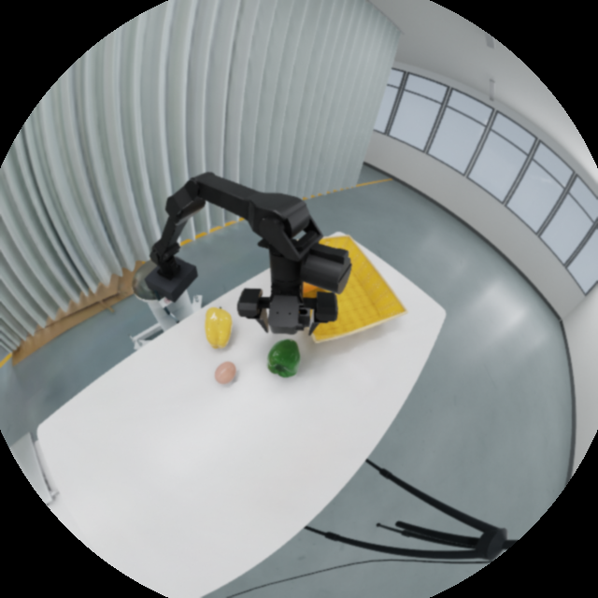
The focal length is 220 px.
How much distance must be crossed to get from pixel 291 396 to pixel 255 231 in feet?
1.273

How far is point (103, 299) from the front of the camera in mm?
1379

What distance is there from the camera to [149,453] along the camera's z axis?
343 mm

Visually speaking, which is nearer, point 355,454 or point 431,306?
point 355,454

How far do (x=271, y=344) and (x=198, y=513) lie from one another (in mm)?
471

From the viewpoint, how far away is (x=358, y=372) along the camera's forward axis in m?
0.575

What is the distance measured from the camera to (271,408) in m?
0.479

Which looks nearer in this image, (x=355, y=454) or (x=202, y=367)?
(x=355, y=454)

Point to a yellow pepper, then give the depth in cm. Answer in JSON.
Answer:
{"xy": [217, 338], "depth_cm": 51.5}

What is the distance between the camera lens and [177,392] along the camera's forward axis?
0.453m

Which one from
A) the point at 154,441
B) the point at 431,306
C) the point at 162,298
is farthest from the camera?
the point at 431,306

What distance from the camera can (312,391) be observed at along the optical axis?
20.62 inches

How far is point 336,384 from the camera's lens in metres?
0.544

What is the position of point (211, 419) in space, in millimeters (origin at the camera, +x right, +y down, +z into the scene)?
(-199, 273, 435)

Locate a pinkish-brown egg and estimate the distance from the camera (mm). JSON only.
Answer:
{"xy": [225, 377], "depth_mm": 471}

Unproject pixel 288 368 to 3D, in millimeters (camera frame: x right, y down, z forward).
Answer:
(-24, 157, 489)

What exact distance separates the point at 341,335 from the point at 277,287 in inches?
9.62

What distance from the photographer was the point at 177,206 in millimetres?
358

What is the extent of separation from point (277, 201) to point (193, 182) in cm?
16.3

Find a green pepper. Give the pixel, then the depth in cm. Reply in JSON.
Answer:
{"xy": [288, 363], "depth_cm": 48.2}
